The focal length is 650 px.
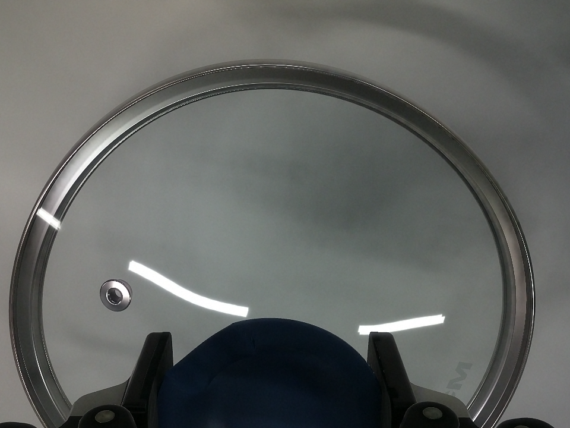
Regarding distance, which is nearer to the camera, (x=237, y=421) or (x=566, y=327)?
(x=237, y=421)

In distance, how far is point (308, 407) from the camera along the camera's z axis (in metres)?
0.178

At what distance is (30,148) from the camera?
0.882ft

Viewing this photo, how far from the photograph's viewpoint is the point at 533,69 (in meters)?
0.262

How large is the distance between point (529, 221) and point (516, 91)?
57 millimetres

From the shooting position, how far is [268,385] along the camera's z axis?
0.175 m

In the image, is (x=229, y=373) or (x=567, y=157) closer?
(x=229, y=373)

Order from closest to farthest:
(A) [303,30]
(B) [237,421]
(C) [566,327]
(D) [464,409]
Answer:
(D) [464,409], (B) [237,421], (A) [303,30], (C) [566,327]

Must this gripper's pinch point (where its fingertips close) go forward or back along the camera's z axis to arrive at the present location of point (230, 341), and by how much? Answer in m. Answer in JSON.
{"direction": "back", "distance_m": 0.028}

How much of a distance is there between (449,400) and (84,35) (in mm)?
191

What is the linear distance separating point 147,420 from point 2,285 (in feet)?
0.540

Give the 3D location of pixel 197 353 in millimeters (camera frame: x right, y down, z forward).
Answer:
(-23, 37, 170)

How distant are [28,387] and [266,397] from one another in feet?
0.302

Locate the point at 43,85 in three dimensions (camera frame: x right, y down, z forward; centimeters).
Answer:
(-9.8, -5.2, 26.1)

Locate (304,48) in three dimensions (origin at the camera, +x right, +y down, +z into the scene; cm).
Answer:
(0.8, -6.5, 25.8)

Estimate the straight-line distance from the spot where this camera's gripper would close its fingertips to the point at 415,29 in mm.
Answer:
140

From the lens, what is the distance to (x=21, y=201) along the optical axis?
0.276m

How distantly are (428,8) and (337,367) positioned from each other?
0.504ft

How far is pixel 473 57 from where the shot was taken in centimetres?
26.0

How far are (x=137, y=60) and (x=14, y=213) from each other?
0.282 feet

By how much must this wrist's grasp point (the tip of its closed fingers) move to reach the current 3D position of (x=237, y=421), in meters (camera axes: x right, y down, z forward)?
(-0.008, 0.015, -0.018)

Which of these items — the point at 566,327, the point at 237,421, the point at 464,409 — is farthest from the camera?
the point at 566,327

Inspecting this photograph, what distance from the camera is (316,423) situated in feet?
0.586

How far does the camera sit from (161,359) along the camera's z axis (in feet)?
0.568

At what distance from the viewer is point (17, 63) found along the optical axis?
25.8 centimetres

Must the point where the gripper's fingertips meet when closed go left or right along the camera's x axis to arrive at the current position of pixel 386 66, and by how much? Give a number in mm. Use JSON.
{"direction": "right", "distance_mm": 45}
